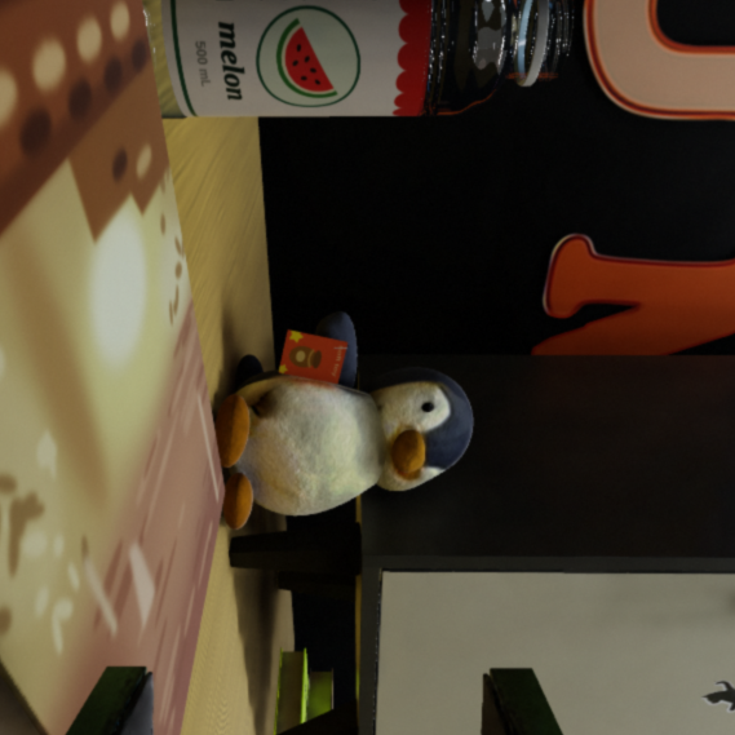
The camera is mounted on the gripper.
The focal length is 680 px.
Could you estimate how far the clear plastic bottle located at x=286, y=63 is from the camera? Round it. Spell it out.
Answer: Eleven inches.
What is the Euclidean distance between the spot at pixel x=587, y=14 and the spot at pixel x=581, y=185? Round it. Spell it out.
Answer: Seven inches.
How much farther from the viewer is the spot at pixel x=587, y=14 than the spot at pixel x=165, y=269? Round it. Spell it out.
Answer: Twenty-two inches.
How far into the scene is the spot at pixel x=579, y=605, counting from the camera? Round it. Spell it out.
Answer: Twenty-three inches.
